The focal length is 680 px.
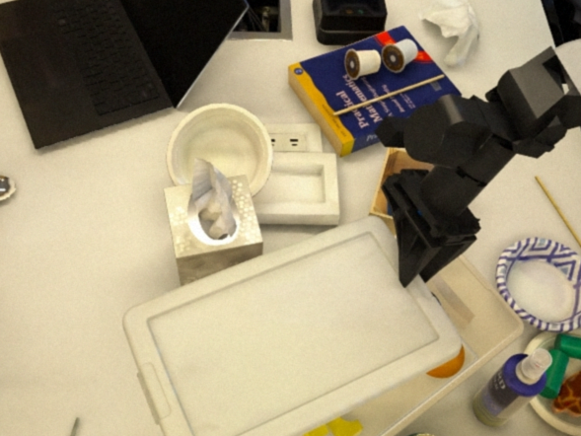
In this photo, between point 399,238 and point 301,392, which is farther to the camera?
point 399,238

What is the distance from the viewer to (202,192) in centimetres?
89.3

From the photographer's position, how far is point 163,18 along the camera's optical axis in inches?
46.23

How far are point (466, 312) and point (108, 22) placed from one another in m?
0.797

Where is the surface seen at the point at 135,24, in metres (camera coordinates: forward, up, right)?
(1.232, 0.349, -0.279)

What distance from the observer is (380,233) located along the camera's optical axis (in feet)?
2.740

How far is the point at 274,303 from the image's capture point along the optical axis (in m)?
0.775

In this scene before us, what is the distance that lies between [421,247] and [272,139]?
427 millimetres

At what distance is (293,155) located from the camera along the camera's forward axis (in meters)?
1.073

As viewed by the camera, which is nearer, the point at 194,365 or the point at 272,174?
the point at 194,365

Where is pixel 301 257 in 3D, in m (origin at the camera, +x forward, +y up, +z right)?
(0.809, -0.047, 0.013)

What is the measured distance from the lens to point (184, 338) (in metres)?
0.744

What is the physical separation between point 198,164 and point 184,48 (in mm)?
377

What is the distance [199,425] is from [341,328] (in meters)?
0.184

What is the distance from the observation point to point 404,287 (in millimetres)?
793

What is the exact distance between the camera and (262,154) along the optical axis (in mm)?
1013

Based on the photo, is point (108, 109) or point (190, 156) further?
point (108, 109)
